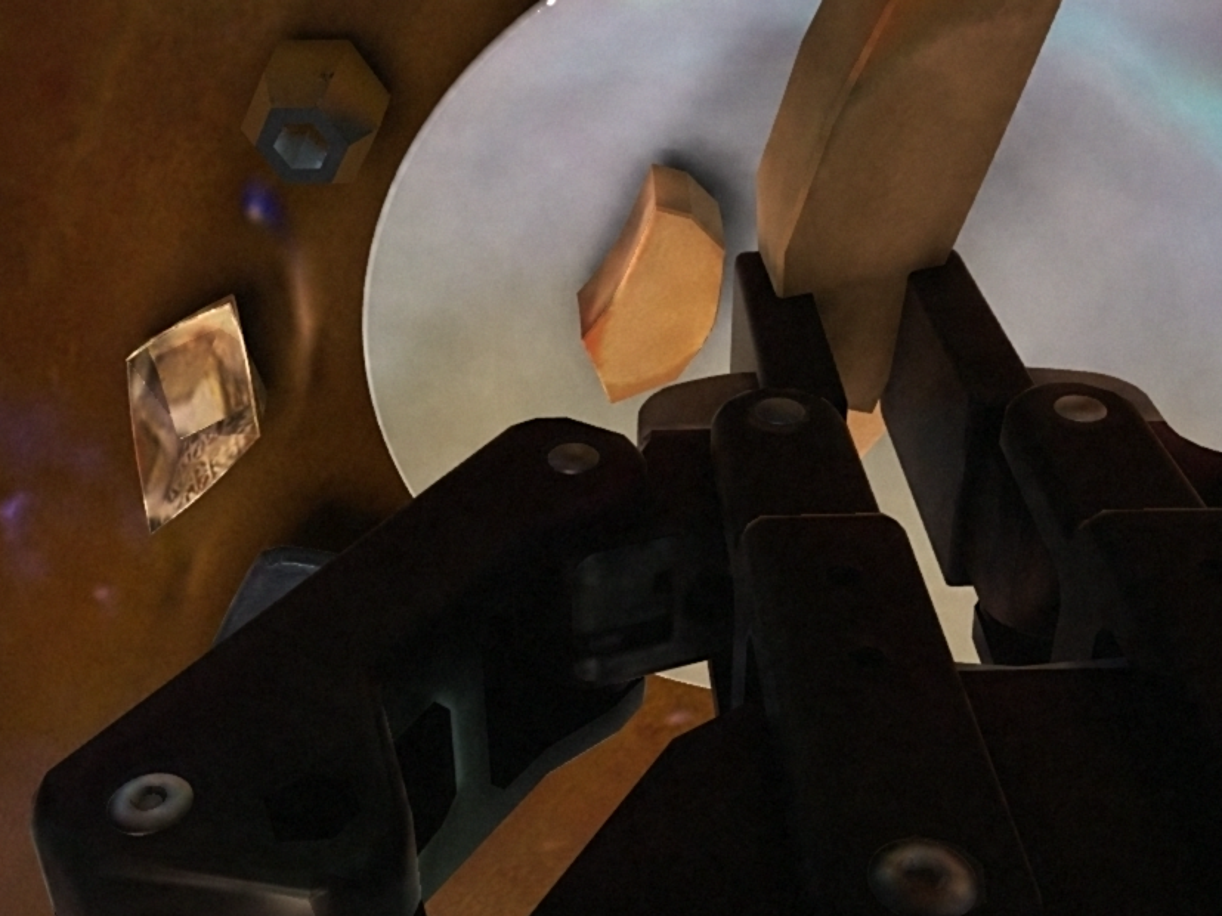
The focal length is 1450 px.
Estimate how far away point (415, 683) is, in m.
0.104
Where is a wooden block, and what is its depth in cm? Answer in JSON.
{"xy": [636, 342], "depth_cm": 32.6}
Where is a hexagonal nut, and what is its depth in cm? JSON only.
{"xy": [321, 99], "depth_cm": 29.6}
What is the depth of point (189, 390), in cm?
35.7
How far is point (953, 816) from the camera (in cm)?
8.0
